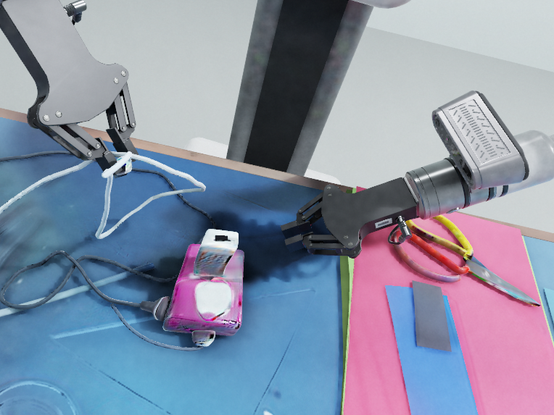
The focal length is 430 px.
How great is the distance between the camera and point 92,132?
1.956ft

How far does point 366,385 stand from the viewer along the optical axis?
1.462ft

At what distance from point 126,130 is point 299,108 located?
1.486ft

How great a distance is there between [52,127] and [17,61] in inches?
72.81

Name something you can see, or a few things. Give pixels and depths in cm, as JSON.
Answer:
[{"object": "dark grey paper strip", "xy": [424, 313], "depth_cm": 51.6}, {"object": "white cord", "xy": [164, 167], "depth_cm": 37.0}, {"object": "dark grey cord", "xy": [132, 303], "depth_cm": 43.5}, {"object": "blue paper strip", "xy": [427, 382], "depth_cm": 46.3}]

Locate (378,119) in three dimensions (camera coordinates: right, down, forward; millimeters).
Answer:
(482, -422, 2123)

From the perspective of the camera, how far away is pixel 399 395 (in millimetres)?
448

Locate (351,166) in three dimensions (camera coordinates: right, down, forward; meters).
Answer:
(0.309, -0.173, 1.849)

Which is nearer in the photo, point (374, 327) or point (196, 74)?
point (374, 327)

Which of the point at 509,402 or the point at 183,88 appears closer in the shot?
the point at 509,402

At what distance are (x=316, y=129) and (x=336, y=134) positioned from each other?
1.20m

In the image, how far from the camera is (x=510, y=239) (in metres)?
0.64

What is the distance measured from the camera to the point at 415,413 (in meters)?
0.44

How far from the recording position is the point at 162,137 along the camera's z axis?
5.555 feet

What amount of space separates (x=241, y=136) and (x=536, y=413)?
0.62 meters

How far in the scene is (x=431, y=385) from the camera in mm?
462

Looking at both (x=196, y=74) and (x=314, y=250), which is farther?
(x=196, y=74)

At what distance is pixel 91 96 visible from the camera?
336mm
